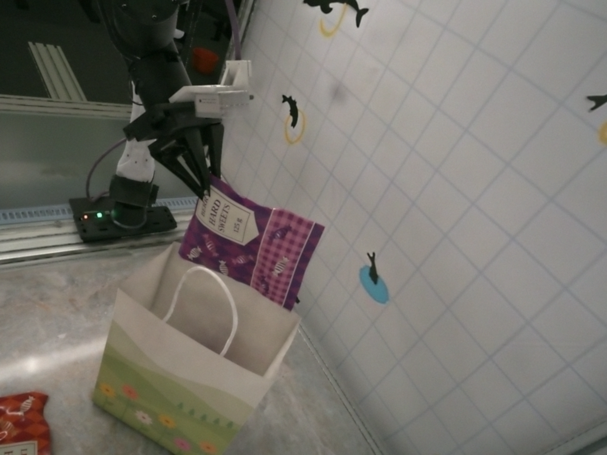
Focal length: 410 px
1. State how much farther from the camera the red-orange tub at (206, 62) is than point (155, 388). (Unit: cm)
~106.7 cm
2. State how much farther from the camera point (386, 304) is than point (219, 432). (Unit: cm)
~22.6 cm
3. State how much farther from the camera point (310, 109) is than point (158, 70). (Unit: cm)
~45.8 cm
4. State how much farther from the camera point (400, 68) is than point (593, 127). (Unit: cm)
~20.0 cm
5. What's the z-distance of the purple candy bag at (284, 236) from the camera in cm?
~44.2 cm
6. Can you estimate how far the purple candy bag at (284, 236) is from the red-orange tub at (206, 62) in cm?
~138.5 cm
